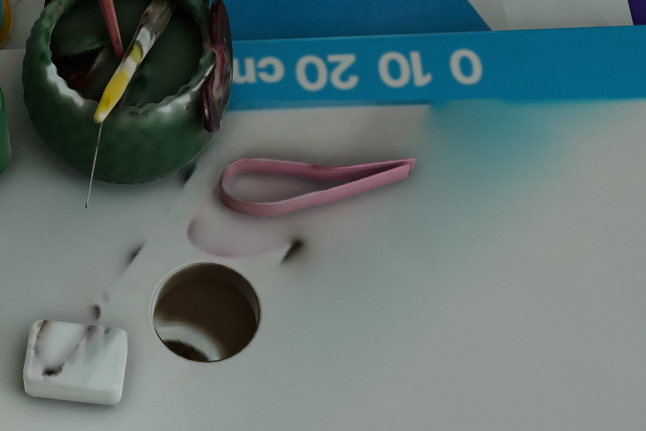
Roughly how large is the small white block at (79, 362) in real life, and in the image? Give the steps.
True size ≈ 5.7 cm
Endpoints: (25, 356), (125, 367)
Size in the image = √((125 - 25)² + (367 - 356)²) = 101 px
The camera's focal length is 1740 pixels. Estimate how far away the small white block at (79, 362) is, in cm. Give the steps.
Distance from the camera = focal length · true size / size in the image = 1740 · 5.7 / 101 = 98.2 cm
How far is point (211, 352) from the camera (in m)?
1.04
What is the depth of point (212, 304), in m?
1.06
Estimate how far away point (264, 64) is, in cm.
112.2
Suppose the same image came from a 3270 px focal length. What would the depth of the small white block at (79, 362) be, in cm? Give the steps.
Distance from the camera = focal length · true size / size in the image = 3270 · 5.7 / 101 = 184.5 cm
